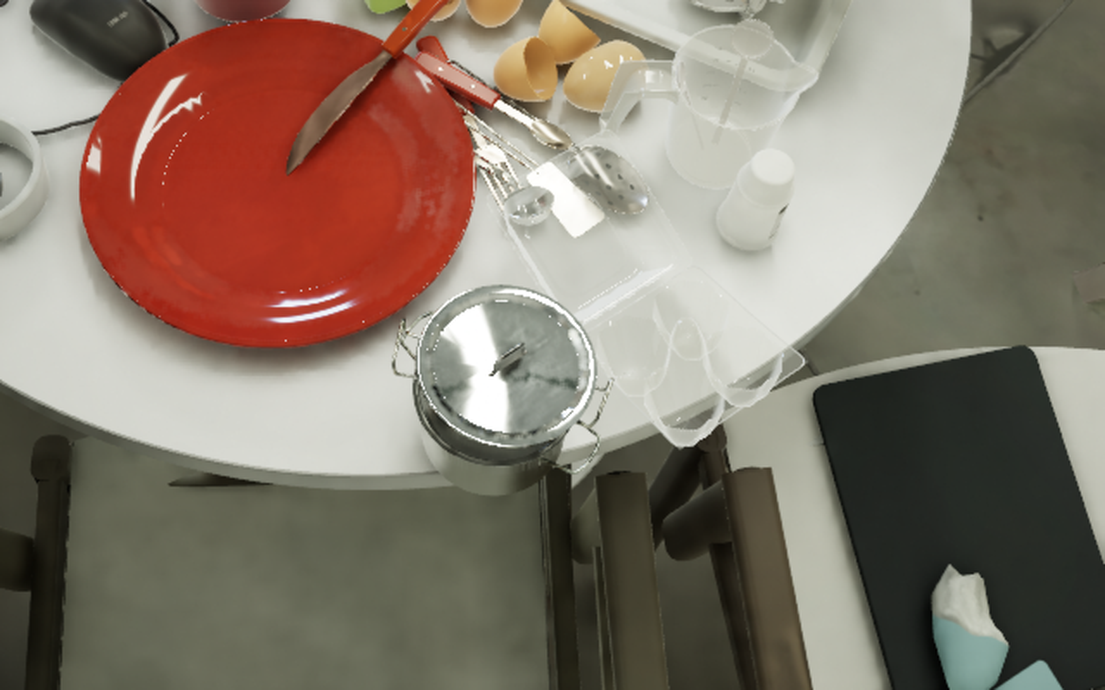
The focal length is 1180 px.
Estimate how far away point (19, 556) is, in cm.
96.5
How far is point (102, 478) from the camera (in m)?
1.021
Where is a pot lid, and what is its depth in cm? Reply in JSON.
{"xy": [467, 354], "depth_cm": 65.7}
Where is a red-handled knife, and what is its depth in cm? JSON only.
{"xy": [359, 78], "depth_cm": 82.2}
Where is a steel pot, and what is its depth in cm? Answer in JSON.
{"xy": [537, 464], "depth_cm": 69.0}
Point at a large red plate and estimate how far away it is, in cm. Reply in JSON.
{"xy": [347, 261], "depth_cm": 77.8}
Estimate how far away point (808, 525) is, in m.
1.073
